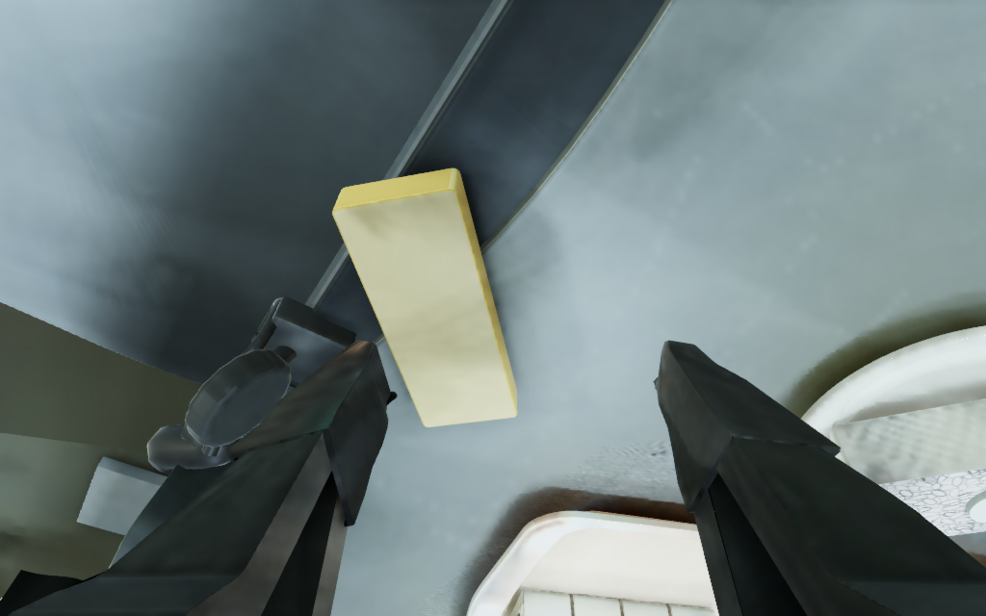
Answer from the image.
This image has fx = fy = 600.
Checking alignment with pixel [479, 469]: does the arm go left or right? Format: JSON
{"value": "left"}
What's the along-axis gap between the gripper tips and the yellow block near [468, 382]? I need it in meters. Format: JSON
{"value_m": 0.032}
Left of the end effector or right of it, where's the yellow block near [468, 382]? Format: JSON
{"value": "left"}
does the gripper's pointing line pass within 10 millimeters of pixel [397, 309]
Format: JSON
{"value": false}
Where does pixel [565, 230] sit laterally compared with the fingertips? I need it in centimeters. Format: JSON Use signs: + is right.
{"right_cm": 1.1}
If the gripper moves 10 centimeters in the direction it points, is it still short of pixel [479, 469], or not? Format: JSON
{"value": false}
